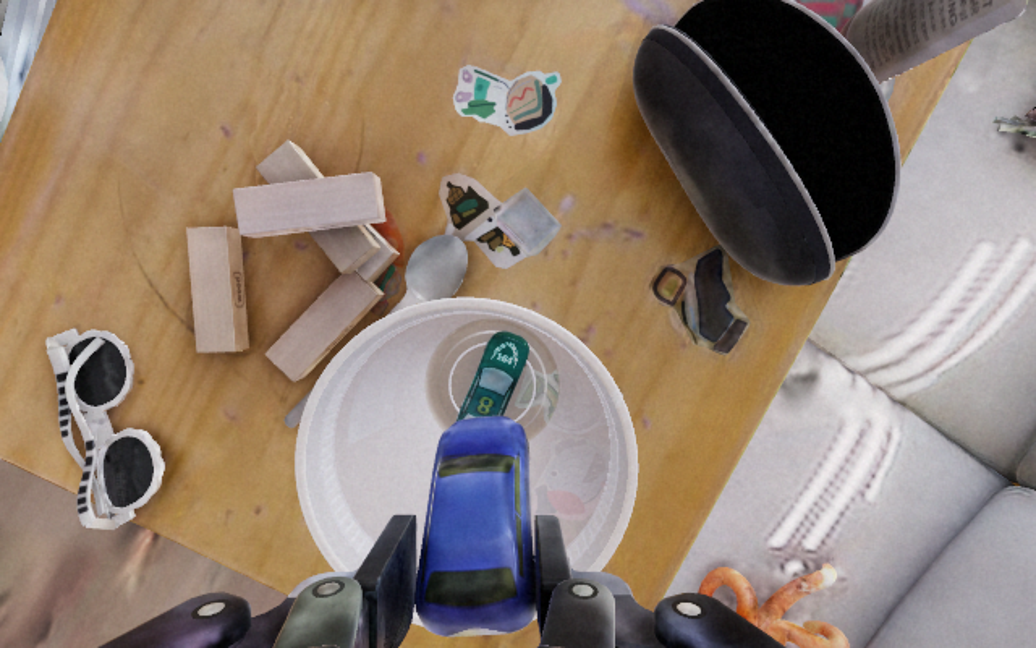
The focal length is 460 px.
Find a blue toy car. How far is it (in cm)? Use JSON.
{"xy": [467, 575], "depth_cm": 11.7}
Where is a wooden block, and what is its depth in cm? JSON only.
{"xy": [350, 253], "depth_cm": 26.2}
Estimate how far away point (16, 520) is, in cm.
129.4
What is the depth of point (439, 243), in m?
0.278
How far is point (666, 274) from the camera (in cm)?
29.0
